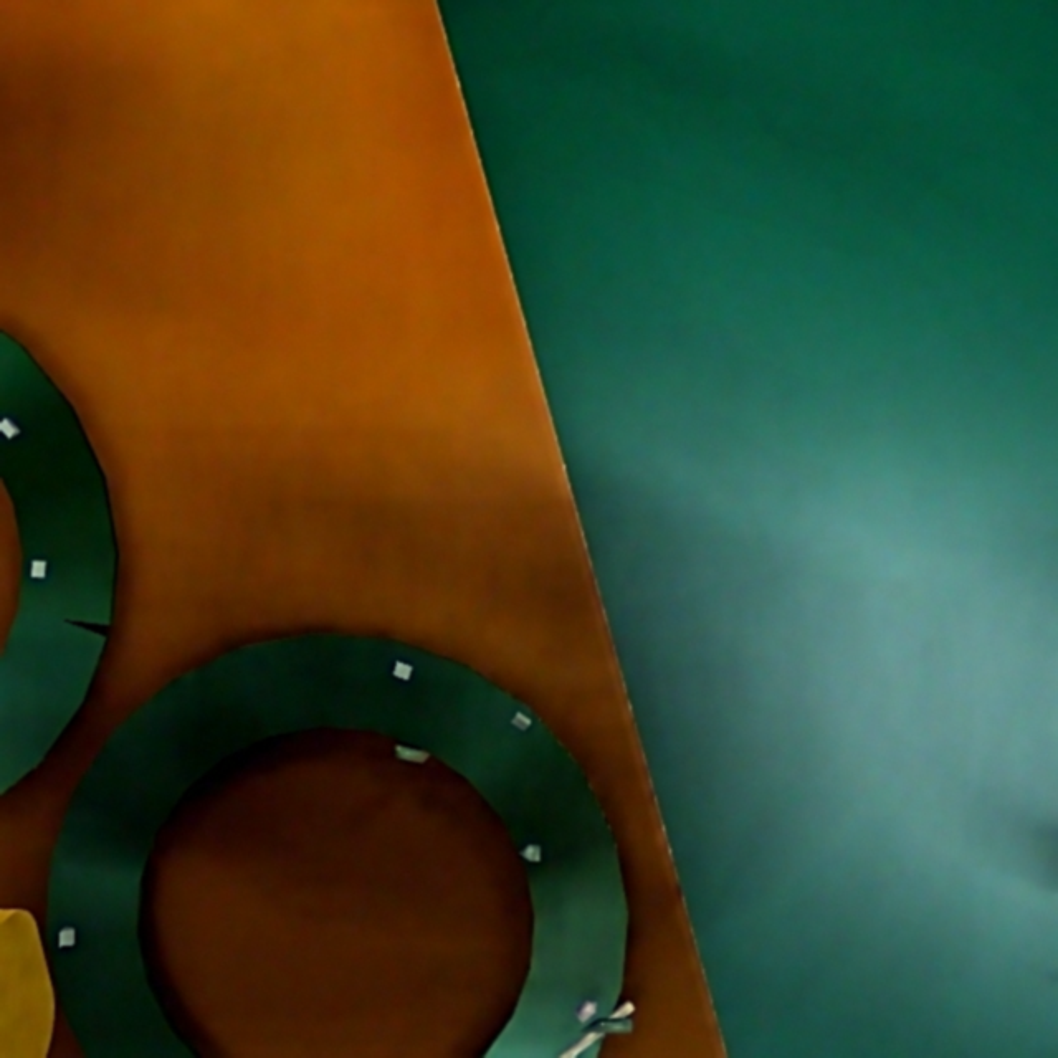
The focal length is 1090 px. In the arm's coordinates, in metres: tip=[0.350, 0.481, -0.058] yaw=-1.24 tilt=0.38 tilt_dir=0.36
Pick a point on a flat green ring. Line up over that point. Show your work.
Flat green ring: pixel (569, 891)
Spot straight below the gripper: (573, 844)
Gap right in the picture ≈ 0.000 m
Gap up in the picture ≈ -0.005 m
Picture right, in the arm's axes = (cos(yaw), sin(yaw)) = (cos(-1.24), sin(-1.24)) = (0.325, -0.946)
Picture up, in the arm's axes = (-sin(yaw), cos(yaw)) = (0.946, 0.325)
Move = gap right · picture right + gap up · picture up = 0.000 · (0.325, -0.946) + (-0.005) · (0.946, 0.325) = (-0.005, -0.002) m
New position = tip + move = (0.350, 0.481) + (-0.005, -0.002) = (0.345, 0.479) m
Length of the move = √((-0.005)² + (-0.002)²) = 0.005 m
Lined up before the move (within 0.02 m)? 0.005 < 0.02, so yes
